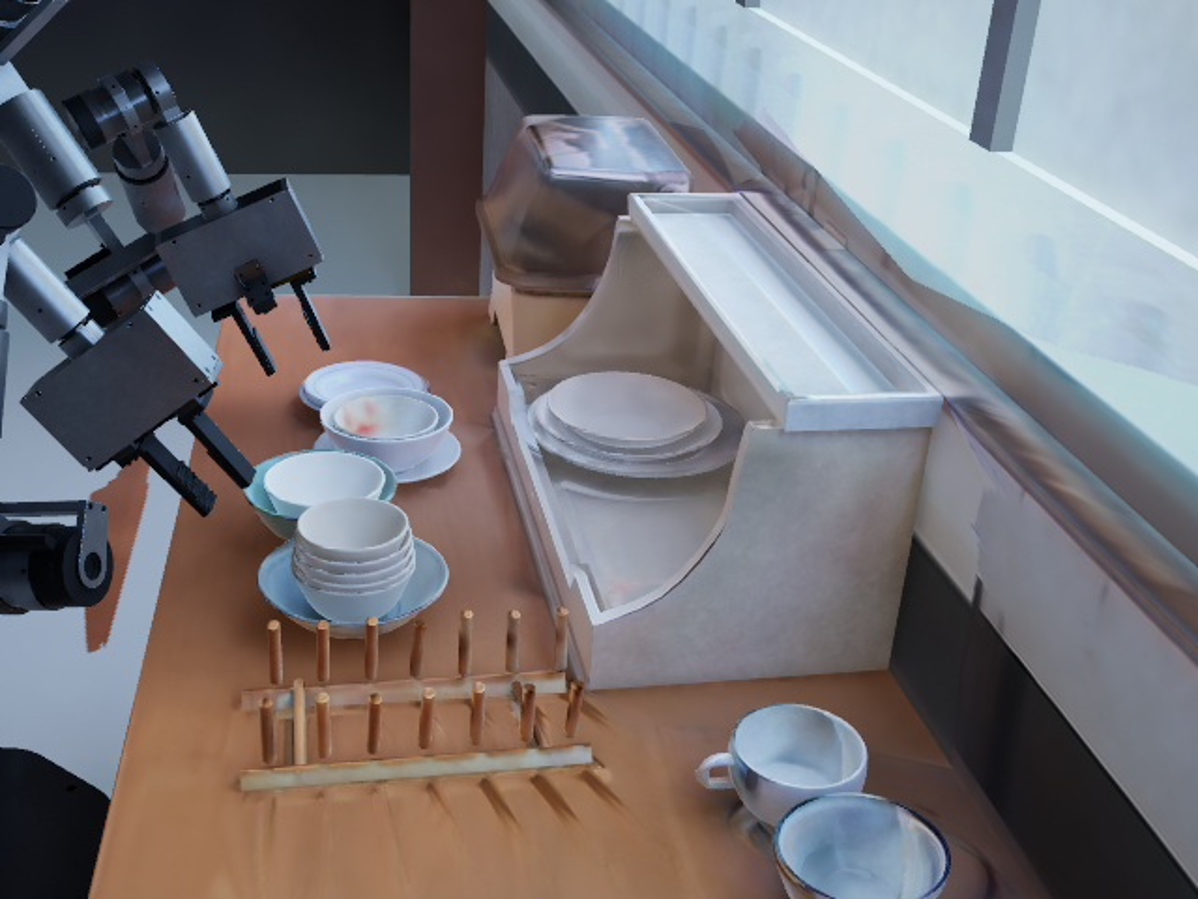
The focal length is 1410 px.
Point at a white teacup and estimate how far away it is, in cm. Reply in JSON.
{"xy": [762, 765], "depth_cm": 112.9}
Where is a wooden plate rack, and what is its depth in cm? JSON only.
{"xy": [418, 768], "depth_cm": 110.1}
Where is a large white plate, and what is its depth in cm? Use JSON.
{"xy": [622, 401], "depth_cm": 164.9}
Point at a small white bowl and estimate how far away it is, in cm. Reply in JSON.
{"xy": [412, 422], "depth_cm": 158.3}
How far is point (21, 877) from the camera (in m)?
1.555
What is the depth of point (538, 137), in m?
1.801
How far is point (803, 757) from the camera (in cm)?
113.3
